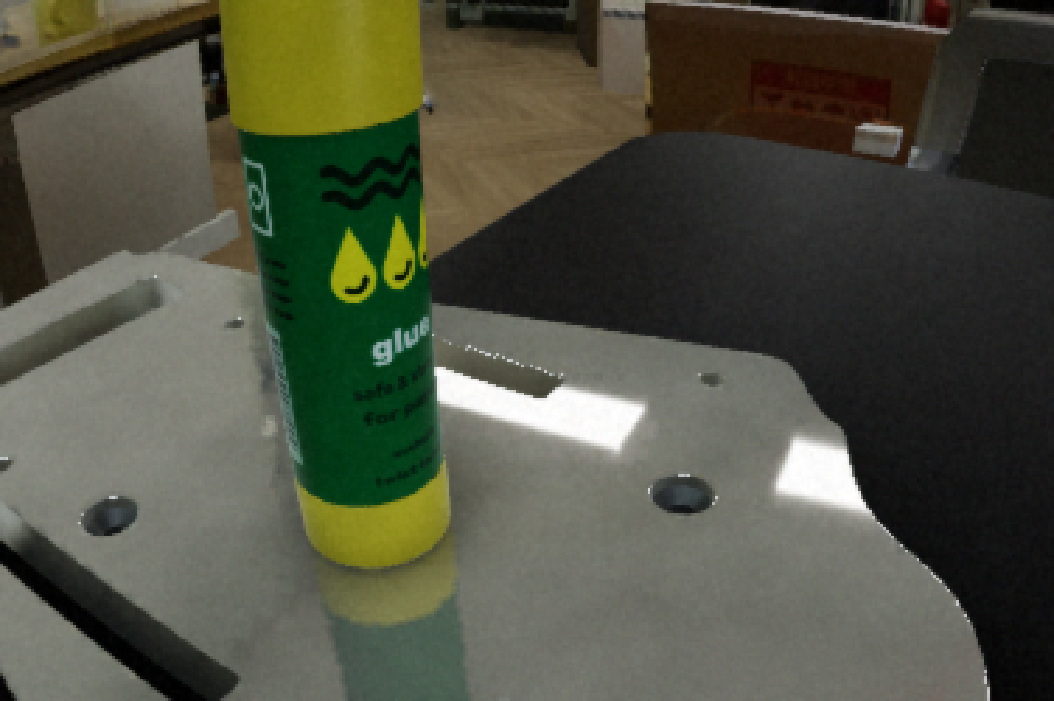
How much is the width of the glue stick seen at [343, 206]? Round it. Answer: 3 centimeters
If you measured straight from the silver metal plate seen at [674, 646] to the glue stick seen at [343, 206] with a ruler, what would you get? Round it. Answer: 9 centimeters
